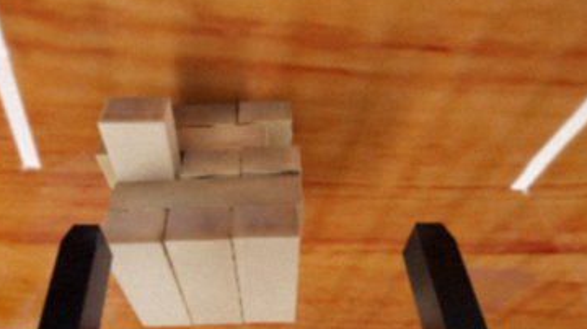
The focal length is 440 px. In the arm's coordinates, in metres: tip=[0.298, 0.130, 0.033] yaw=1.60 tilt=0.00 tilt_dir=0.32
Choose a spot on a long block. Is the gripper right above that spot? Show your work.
Long block: at (127, 145)
Spot straight below the gripper: (254, 55)
Gap right in the picture ≈ -0.048 m
Gap up in the picture ≈ -0.009 m
Picture right, in the arm's axes = (cos(yaw), sin(yaw)) = (cos(1.60), sin(1.60)) = (-0.029, 1.000)
Picture up, in the arm's axes = (-sin(yaw), cos(yaw)) = (-1.000, -0.029)
Move = gap right · picture right + gap up · picture up = -0.048 · (-0.029, 1.000) + (-0.009) · (-1.000, -0.029) = (0.010, -0.048) m
Target = tip + move = (0.298, 0.130) + (0.010, -0.048) = (0.308, 0.082) m
Length of the move = √(0.010² + (-0.048)²) = 0.049 m
Lined up (within 0.02 m)? 0.049 ≥ 0.02, so no
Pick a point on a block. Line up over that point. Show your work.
Block: at (134, 235)
Spot straight below the gripper: (254, 55)
Gap right in the picture ≈ -0.045 m
Gap up in the picture ≈ -0.029 m
Picture right, in the arm's axes = (cos(yaw), sin(yaw)) = (cos(1.60), sin(1.60)) = (-0.029, 1.000)
Picture up, in the arm's axes = (-sin(yaw), cos(yaw)) = (-1.000, -0.029)
Move = gap right · picture right + gap up · picture up = -0.045 · (-0.029, 1.000) + (-0.029) · (-1.000, -0.029) = (0.030, -0.044) m
Target = tip + move = (0.298, 0.130) + (0.030, -0.044) = (0.328, 0.086) m
Length of the move = √(0.030² + (-0.044)²) = 0.053 m
Lined up already (within 0.02 m)? 0.053 ≥ 0.02, so no
